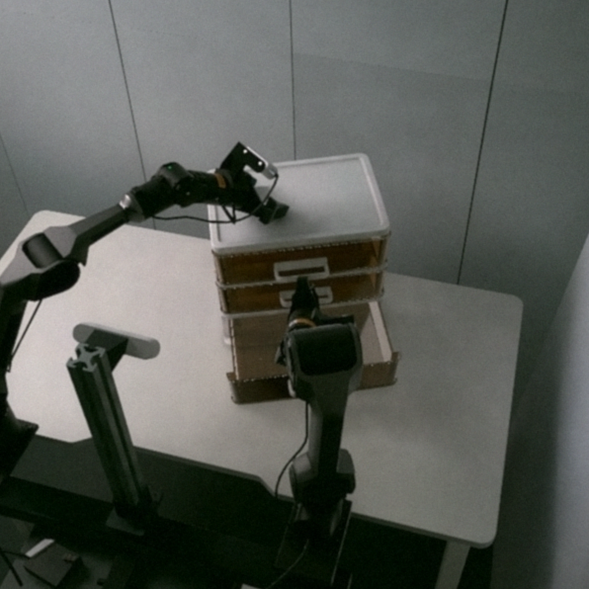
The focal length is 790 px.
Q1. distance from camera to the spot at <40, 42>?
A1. Approximately 1.77 meters.

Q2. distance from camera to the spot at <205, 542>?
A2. Approximately 1.34 meters.

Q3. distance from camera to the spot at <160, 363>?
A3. Approximately 1.63 meters.

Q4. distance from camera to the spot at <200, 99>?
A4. Approximately 1.75 meters.

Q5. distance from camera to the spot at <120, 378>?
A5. Approximately 1.61 meters.

